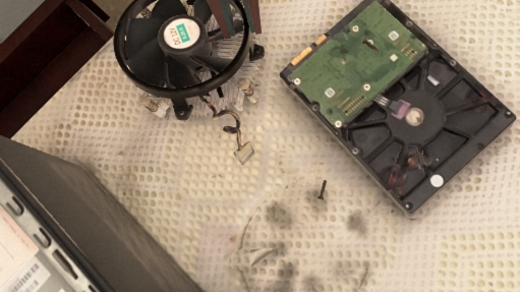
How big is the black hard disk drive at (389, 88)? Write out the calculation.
True size ~ 14.4 cm
Edges: (332, 27), (464, 169)
Apparent size = sqrt((464 - 332)**2 + (169 - 27)**2) = 194 px
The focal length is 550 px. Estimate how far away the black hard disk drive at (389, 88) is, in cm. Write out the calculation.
Depth = focal length * true size / apparent size = 550 * 14.4 / 194 = 40.8 cm
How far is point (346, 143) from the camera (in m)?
0.387
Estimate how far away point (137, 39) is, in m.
0.396
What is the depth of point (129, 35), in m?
0.395
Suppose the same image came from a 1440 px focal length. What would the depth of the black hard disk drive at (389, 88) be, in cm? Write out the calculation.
Depth = focal length * true size / apparent size = 1440 * 14.4 / 194 = 106.9 cm
